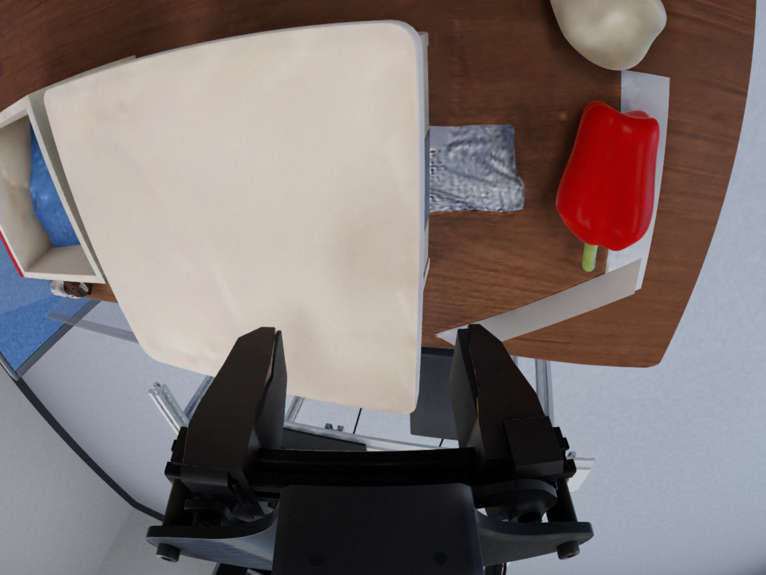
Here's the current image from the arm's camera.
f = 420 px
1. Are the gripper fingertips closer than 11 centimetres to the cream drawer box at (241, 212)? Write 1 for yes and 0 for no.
1
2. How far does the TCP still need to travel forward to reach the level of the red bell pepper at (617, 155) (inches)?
About 2.2 inches
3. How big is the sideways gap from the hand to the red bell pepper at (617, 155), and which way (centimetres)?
10.2 centimetres to the right
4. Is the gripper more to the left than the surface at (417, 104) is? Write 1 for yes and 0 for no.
1
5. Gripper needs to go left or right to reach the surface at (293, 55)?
Left
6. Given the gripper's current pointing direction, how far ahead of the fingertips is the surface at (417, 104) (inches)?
About 0.7 inches
